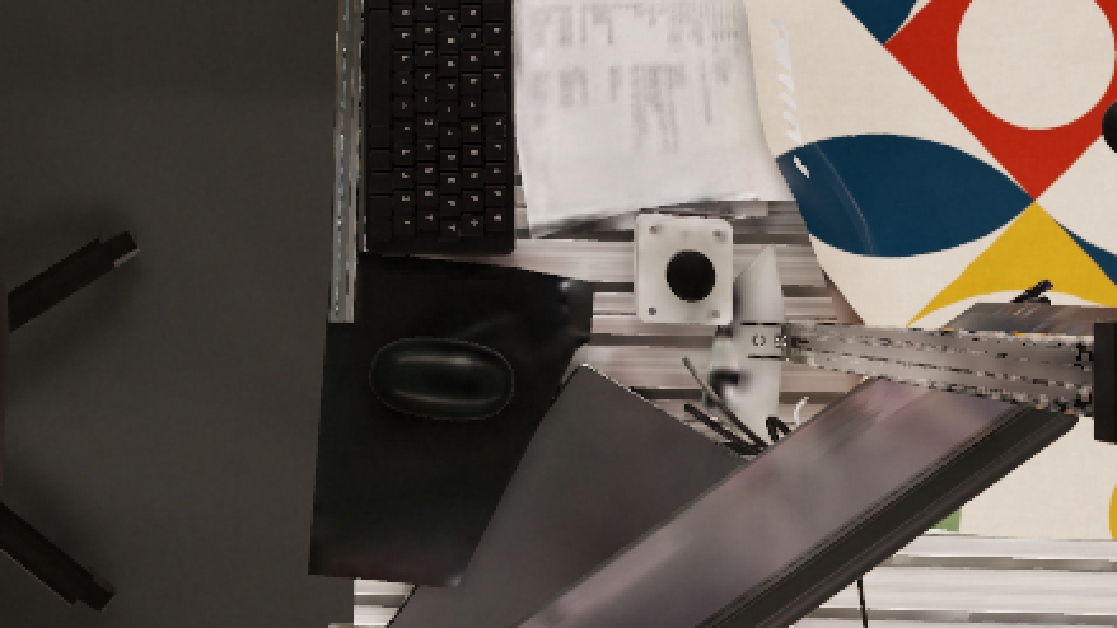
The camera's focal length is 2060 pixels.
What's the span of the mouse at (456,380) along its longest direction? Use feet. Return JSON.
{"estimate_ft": 0.4}
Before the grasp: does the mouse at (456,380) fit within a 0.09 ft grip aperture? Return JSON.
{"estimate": false}
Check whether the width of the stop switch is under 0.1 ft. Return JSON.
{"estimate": false}
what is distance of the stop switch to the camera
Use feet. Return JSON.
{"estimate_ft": 4.9}
